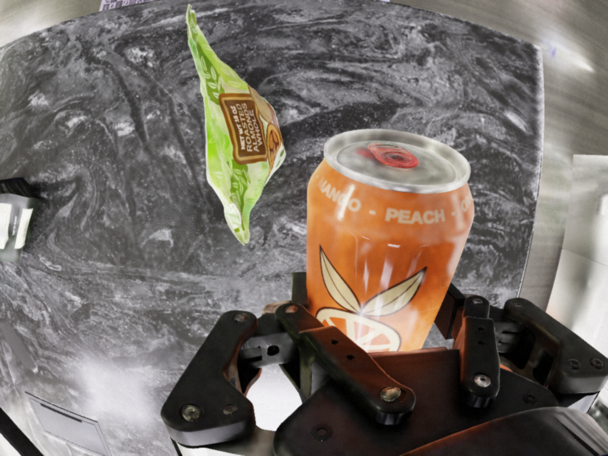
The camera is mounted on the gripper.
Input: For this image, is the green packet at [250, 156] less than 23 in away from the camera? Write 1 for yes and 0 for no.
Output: 1
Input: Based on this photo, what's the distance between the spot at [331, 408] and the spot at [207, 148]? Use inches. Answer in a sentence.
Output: I'd say 6 in.
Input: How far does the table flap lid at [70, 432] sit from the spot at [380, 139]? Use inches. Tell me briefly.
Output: About 32 in, straight-line.
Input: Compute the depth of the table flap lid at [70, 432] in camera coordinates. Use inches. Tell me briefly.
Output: Maybe 18 in.
